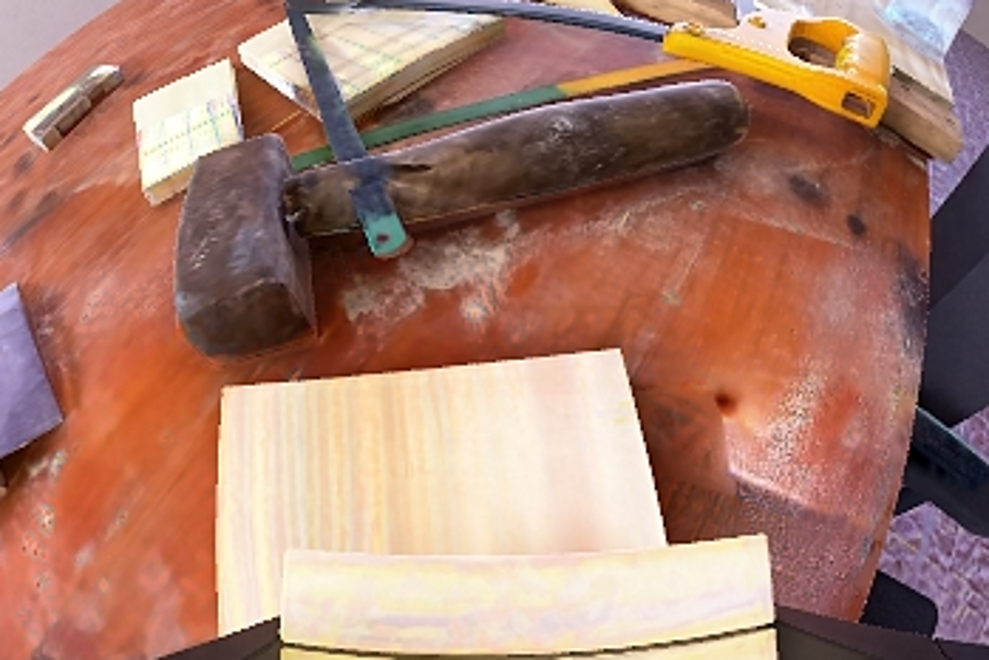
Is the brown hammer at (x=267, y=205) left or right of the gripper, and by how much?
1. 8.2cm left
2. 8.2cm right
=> 1.
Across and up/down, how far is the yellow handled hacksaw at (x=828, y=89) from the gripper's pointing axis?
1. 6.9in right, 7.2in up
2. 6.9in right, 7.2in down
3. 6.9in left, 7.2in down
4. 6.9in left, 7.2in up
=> 1.
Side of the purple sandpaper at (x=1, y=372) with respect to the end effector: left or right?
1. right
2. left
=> 2.
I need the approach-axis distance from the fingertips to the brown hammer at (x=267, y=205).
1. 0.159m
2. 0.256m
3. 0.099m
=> 3.
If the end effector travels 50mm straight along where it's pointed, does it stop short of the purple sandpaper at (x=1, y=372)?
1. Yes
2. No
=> 1.
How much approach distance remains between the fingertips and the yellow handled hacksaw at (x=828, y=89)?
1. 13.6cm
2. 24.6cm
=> 1.
